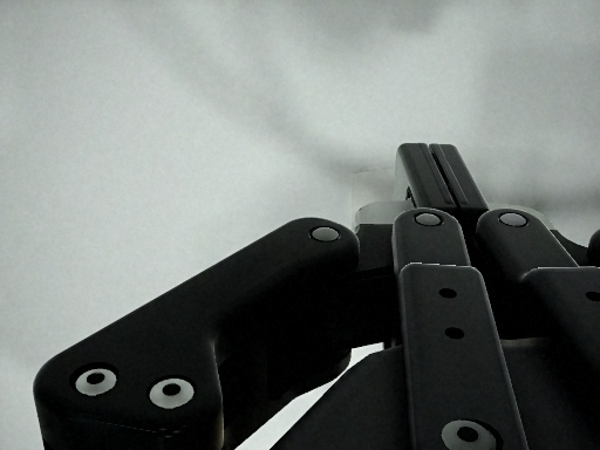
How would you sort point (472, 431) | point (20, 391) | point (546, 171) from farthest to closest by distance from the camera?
point (20, 391) > point (546, 171) > point (472, 431)

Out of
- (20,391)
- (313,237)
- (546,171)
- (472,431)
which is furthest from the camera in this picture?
(20,391)

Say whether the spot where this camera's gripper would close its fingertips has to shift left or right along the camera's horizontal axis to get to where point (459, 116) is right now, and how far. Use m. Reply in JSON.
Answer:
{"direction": "right", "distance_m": 0.026}

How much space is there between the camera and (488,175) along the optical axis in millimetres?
259

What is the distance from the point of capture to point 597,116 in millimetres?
250

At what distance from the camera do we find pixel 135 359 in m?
0.091

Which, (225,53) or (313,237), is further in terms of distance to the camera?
(225,53)

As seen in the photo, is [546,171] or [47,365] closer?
[47,365]

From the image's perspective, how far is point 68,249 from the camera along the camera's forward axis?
0.879ft

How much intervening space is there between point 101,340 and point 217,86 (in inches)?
6.29

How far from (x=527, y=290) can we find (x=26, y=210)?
8.04 inches

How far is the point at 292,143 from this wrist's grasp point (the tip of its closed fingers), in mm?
87

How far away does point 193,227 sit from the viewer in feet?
0.870

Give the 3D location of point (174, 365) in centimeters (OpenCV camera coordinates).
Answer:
(-1.6, 1.8, 9.0)

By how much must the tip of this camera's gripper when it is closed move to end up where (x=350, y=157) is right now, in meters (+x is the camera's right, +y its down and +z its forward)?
(-0.011, -0.013, 0.082)

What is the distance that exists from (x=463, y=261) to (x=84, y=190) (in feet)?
0.584

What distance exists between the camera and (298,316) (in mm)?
125

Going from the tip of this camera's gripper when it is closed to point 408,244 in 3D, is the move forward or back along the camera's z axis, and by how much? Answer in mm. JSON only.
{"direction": "back", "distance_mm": 54}

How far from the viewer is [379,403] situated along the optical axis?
0.088 meters

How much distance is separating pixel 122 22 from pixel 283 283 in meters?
0.153

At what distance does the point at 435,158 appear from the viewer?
0.159 m

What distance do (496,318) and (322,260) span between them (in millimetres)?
37

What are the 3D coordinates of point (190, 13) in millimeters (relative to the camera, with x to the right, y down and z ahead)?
(-35, -68, 231)

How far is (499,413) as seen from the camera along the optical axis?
0.254 feet

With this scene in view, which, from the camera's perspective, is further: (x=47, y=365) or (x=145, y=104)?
(x=145, y=104)

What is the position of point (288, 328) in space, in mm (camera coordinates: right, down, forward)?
(-2, 19, 134)
